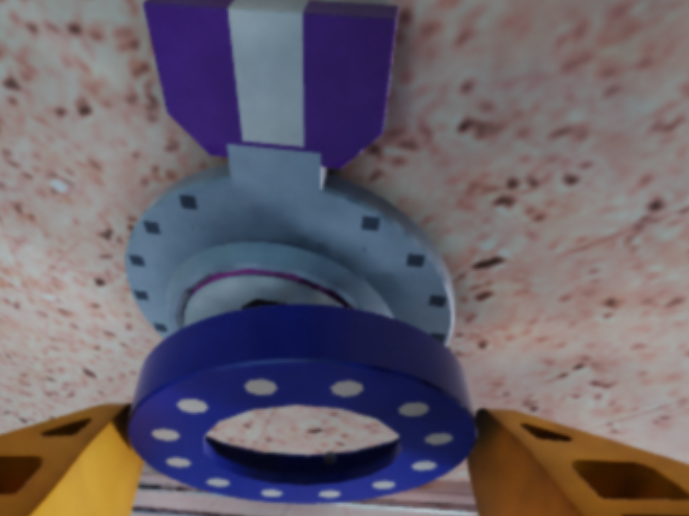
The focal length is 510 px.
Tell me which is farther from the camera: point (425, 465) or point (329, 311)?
point (425, 465)

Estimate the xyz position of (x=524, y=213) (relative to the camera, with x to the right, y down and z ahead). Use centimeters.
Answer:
(3.1, -0.7, 9.1)

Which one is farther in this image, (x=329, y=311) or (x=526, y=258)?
(x=526, y=258)

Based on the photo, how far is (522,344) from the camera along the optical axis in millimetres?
114

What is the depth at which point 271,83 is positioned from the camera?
0.07 metres

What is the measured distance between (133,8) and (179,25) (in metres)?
0.01

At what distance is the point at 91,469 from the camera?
73mm

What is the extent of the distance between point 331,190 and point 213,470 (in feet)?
0.19

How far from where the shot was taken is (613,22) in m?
0.07

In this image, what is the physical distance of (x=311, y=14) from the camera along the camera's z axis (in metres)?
0.07

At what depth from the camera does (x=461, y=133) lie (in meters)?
0.08

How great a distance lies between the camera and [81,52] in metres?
0.08

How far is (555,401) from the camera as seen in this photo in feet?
0.42

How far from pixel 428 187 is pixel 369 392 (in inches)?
1.46

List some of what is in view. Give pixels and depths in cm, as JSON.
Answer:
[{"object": "silver medal", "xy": [286, 64], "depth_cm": 7.2}, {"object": "bezel", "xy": [162, 434], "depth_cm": 8.2}]

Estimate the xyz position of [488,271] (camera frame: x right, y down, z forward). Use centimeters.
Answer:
(2.8, 0.3, 10.1)

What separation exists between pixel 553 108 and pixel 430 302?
0.133 feet

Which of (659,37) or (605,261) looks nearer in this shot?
(659,37)
